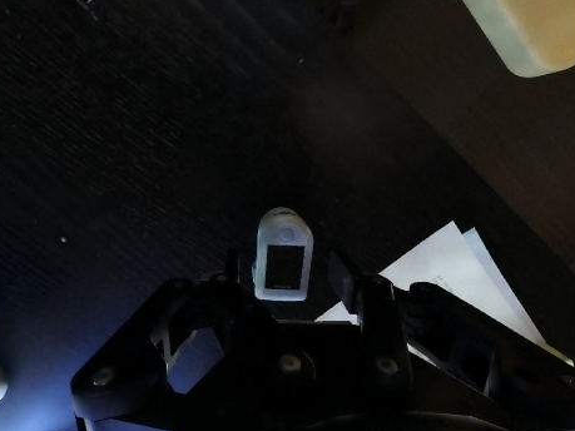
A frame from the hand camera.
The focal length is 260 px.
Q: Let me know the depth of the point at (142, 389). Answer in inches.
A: 2.3 inches
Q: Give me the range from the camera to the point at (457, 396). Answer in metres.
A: 0.074 metres
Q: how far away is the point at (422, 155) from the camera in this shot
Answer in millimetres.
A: 203 millimetres
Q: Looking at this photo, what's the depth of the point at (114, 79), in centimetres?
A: 15.2 centimetres
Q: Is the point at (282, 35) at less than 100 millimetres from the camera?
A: no
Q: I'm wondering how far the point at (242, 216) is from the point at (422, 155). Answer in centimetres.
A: 13.6 centimetres
